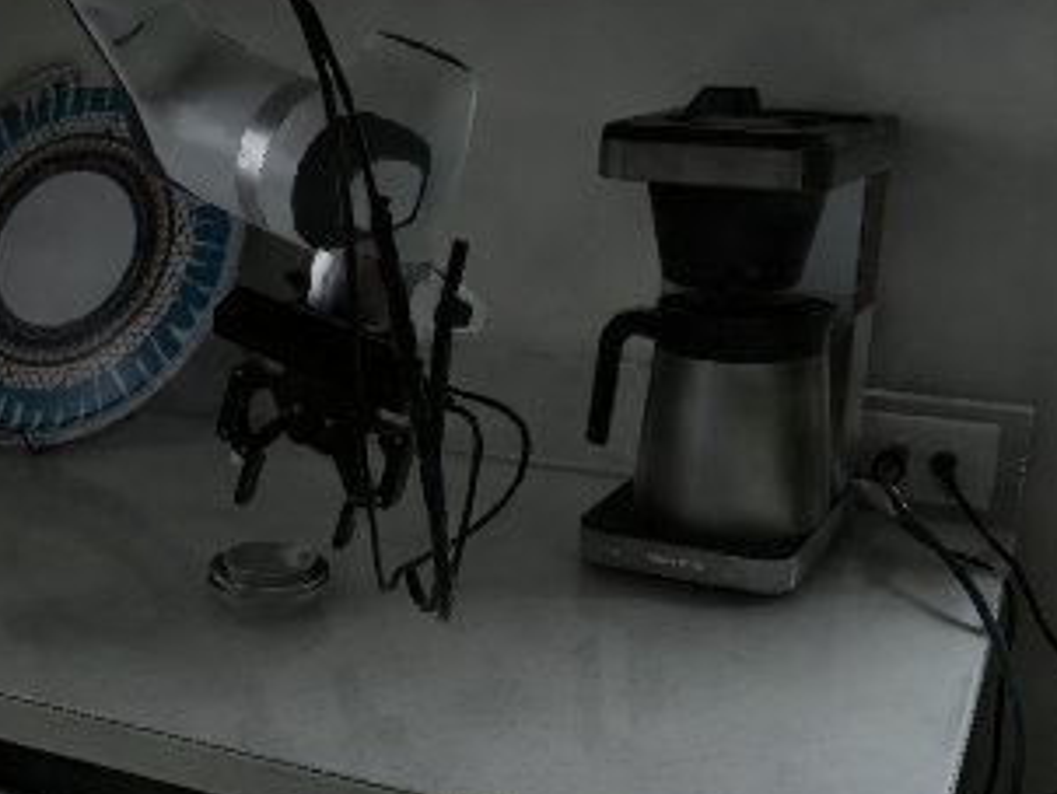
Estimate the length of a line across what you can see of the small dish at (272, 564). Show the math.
Physical span ≈ 6.7 cm
Edge pixels: (224, 564), (315, 564)
Apparent span = 315 - 224 = 91 px
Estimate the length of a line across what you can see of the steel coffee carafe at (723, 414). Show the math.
Physical span ≈ 18.2 cm
Edge pixels: (591, 408), (828, 420)
Apparent span = √((828 - 591)² + (420 - 408)²) = 237 px
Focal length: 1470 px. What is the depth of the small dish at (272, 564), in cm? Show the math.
Depth = focal length × physical span / apparent span = 1470 × 6.7 / 91 = 108.2 cm
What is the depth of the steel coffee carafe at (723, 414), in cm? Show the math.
Depth = focal length × physical span / apparent span = 1470 × 18.2 / 237 = 112.9 cm
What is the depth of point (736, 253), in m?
1.061
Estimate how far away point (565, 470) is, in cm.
141.9
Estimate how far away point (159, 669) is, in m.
0.984
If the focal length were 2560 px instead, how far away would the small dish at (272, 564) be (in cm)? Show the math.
Depth = focal length × physical span / apparent span = 2560 × 6.7 / 91 = 188.5 cm
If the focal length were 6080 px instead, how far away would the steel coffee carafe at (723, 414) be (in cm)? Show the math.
Depth = focal length × physical span / apparent span = 6080 × 18.2 / 237 = 466.9 cm
